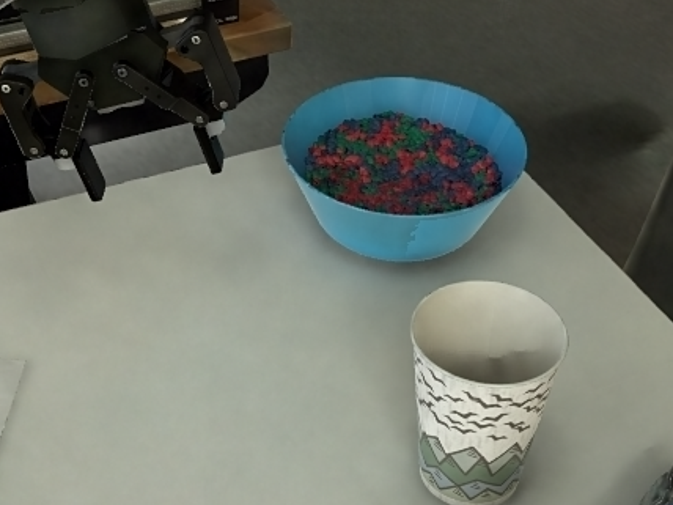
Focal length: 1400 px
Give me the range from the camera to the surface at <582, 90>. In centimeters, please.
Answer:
261.7 cm.
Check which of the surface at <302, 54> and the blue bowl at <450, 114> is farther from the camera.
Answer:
It's the surface at <302, 54>.
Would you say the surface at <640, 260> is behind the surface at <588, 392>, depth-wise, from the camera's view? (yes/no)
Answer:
Yes
